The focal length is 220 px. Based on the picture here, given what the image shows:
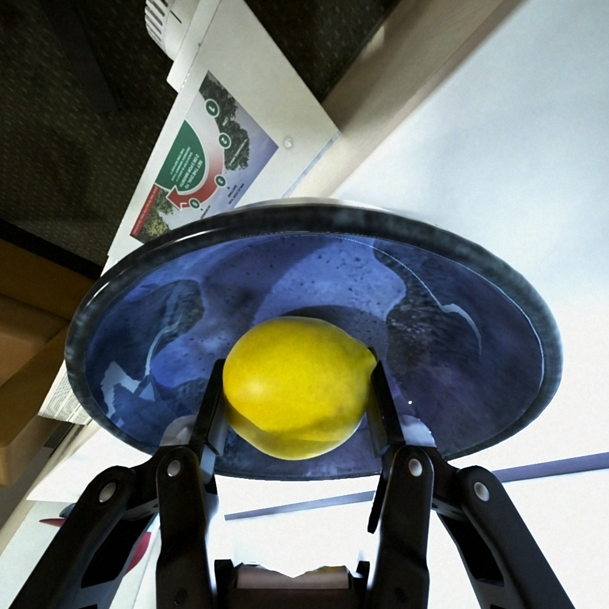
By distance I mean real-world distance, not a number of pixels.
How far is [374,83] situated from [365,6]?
22.41 inches

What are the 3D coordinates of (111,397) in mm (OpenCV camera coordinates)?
(-81, 39, 95)

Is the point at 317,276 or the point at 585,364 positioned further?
the point at 585,364

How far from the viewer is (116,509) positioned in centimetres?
6.7

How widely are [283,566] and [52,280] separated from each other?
115.5 cm

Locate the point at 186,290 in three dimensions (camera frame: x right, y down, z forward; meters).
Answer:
(-0.052, -0.006, 0.100)

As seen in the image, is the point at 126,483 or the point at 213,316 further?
the point at 213,316

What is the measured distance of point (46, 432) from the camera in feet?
3.021

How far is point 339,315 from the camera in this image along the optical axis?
5.11 inches

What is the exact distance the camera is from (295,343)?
0.298 feet

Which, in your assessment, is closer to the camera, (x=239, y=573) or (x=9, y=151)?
(x=239, y=573)

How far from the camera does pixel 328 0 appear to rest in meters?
0.520

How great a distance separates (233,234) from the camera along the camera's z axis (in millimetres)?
44

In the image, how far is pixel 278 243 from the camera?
0.307ft

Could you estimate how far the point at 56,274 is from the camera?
0.865m

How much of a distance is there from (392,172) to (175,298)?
10.5cm

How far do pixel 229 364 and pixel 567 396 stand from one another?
0.346m
